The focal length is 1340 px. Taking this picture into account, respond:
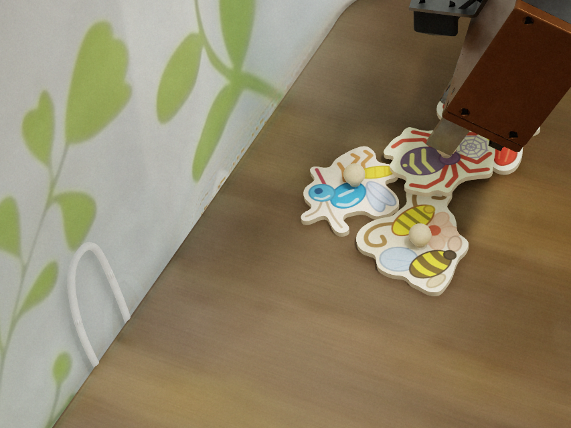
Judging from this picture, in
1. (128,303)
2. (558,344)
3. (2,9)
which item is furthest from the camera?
(128,303)

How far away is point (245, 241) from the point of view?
764 mm

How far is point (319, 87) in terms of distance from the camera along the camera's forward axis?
2.782 feet

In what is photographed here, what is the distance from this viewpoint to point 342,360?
0.701m

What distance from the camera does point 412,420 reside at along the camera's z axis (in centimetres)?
67.2

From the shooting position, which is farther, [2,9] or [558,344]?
[558,344]

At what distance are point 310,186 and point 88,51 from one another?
20.1 centimetres

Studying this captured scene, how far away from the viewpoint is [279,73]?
0.885m

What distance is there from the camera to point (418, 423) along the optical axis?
26.39 inches

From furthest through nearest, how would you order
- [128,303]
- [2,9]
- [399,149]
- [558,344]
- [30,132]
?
[399,149]
[128,303]
[558,344]
[30,132]
[2,9]

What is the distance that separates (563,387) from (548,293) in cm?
6.1

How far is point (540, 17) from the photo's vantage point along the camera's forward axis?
603 mm

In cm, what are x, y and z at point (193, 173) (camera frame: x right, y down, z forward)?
(-5.5, -2.4, 80.5)

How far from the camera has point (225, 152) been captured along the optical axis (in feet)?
2.876

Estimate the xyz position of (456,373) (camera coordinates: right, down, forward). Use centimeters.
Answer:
(8.8, 8.2, 68.9)

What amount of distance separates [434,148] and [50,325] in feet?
0.786

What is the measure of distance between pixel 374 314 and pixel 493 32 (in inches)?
6.86

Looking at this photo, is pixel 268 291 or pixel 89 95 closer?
pixel 89 95

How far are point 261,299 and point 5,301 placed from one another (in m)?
0.161

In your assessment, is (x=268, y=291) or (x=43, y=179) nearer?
(x=43, y=179)

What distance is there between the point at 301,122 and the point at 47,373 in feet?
0.779

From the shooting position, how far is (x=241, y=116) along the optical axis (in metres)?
0.874

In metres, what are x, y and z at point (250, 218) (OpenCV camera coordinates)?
(-0.021, 0.003, 0.777)
